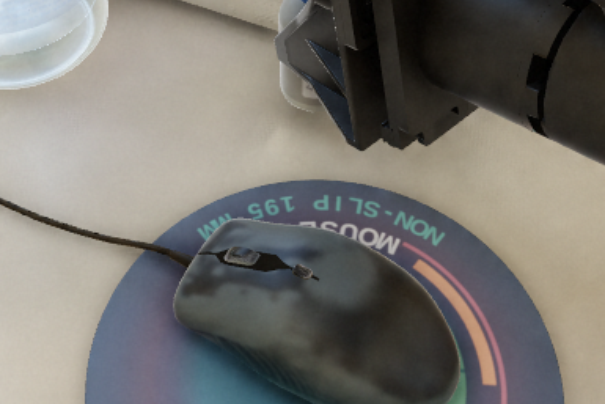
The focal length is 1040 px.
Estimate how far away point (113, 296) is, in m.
0.45
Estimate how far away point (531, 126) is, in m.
0.35
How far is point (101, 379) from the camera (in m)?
0.42
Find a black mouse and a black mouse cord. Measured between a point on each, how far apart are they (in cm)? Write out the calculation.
Black mouse: pixel (332, 352), depth ≈ 39.5 cm
Black mouse cord: pixel (79, 231), depth ≈ 46.5 cm
Offset in the image plane ≈ 11.6 cm
Depth offset = 46.5 − 39.5 = 7.0 cm
Total distance = √(offset in the image plane² + depth offset²) = √(11.6² + 7.0²) = 13.5 cm
